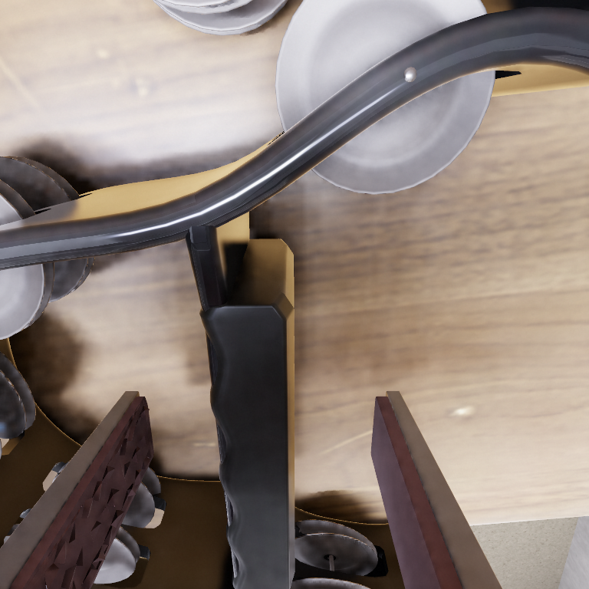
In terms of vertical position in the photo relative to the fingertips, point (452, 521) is further down.
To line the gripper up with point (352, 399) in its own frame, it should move 2.8 cm right and 1.1 cm down.
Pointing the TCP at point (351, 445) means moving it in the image down.
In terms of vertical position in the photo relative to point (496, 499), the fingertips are further up.
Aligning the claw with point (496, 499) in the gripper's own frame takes 8.9 cm right and 6.1 cm down.
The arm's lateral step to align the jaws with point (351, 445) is 2.9 cm right.
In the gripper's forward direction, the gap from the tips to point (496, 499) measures 3.1 cm.
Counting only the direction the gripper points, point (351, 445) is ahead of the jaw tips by 2.8 cm.
